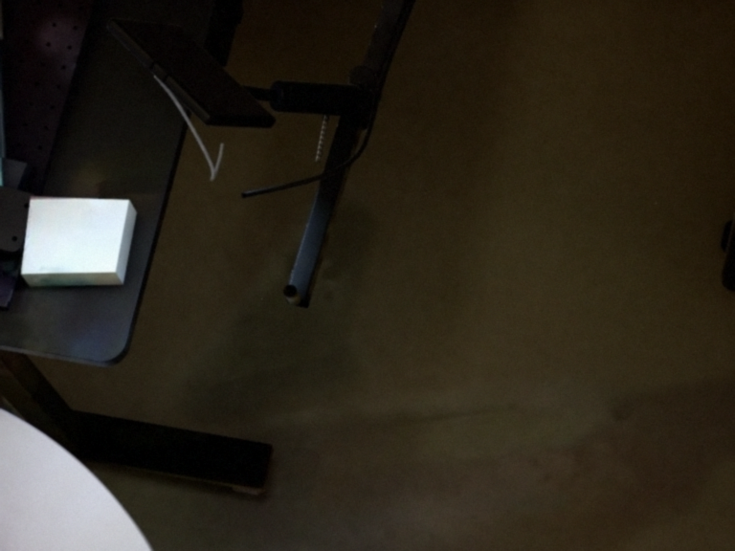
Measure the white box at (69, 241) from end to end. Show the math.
True span ≈ 11.4 cm
Opposite edges: (24, 240), (130, 244)
Span in the image = √((130 − 24)² + (244 − 240)²) = 106 px
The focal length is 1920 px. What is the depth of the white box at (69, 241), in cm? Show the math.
Distance from the camera = focal length × true span ÷ span in the image = 1920 × 11.4 ÷ 106 = 206.5 cm
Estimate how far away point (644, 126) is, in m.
3.04
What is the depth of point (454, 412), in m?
2.90
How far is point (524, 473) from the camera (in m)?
2.85
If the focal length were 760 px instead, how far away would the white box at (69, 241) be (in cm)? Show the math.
Distance from the camera = focal length × true span ÷ span in the image = 760 × 11.4 ÷ 106 = 81.7 cm
